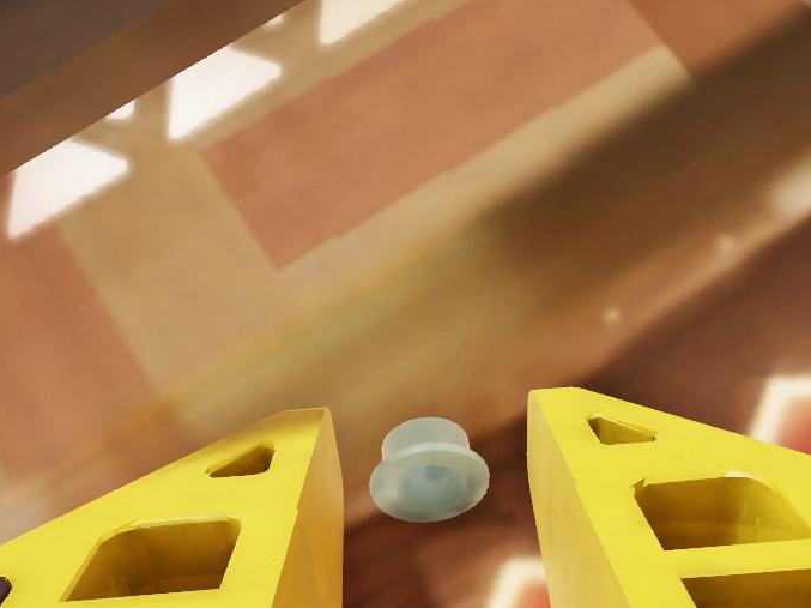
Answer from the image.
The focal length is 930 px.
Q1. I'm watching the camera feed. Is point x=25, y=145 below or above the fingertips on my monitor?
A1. above

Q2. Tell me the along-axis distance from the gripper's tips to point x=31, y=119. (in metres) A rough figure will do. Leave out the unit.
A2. 0.03

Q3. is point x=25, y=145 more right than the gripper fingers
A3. no

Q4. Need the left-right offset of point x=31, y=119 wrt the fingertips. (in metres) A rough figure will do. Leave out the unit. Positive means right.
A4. -0.04

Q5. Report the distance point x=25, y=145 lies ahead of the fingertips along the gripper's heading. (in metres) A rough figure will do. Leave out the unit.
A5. 0.03

